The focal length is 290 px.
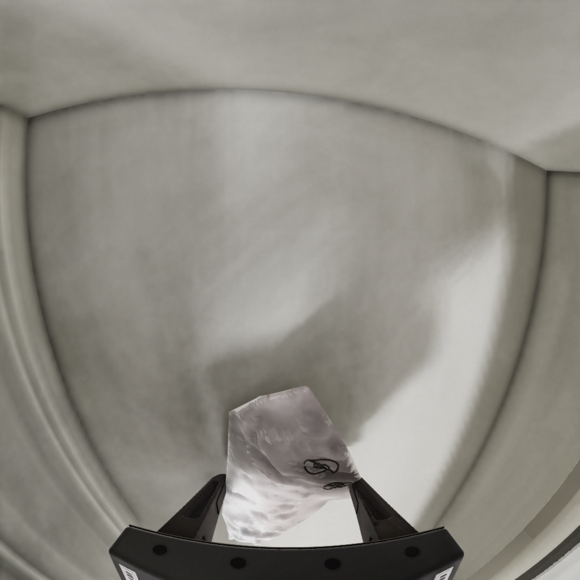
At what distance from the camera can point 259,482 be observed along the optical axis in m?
0.13

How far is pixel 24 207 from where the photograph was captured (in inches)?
3.64

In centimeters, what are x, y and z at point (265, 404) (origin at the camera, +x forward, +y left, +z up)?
(11.2, 1.0, -4.7)

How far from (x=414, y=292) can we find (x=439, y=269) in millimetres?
24

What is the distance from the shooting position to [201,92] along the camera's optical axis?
0.10 m

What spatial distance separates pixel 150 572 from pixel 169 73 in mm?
174

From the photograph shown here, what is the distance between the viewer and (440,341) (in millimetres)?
188

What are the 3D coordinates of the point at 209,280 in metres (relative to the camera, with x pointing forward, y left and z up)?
(0.131, 0.037, 0.005)

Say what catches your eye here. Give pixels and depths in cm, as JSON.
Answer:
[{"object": "crumpled white trash", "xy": [269, 452], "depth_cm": 11.6}]

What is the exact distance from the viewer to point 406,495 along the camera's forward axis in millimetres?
253

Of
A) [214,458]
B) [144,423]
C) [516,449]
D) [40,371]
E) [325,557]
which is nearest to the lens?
[325,557]

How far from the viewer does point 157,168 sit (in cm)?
11.0

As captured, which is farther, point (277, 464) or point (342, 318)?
point (342, 318)

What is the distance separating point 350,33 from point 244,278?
0.11m

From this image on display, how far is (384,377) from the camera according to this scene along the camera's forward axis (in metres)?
0.18

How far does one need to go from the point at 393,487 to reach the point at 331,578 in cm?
23.3

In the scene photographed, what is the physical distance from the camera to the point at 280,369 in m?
0.15

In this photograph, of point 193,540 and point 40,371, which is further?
point 40,371
